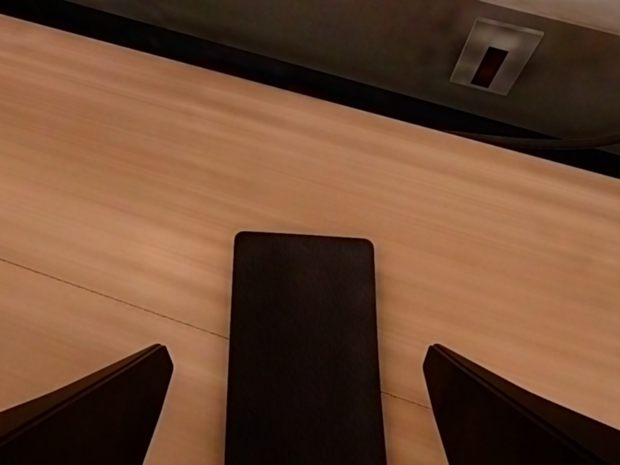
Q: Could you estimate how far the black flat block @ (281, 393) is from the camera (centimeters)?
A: Roughly 13.6cm.
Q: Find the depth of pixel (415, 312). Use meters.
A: Close to 0.176m.
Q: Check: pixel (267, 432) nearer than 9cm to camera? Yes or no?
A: No
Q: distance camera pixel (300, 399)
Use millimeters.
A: Pixel (300, 399) sits about 135mm away.
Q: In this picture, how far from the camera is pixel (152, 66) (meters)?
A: The depth is 0.236m.
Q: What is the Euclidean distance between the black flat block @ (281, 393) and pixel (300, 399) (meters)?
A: Best guess: 0.007m.
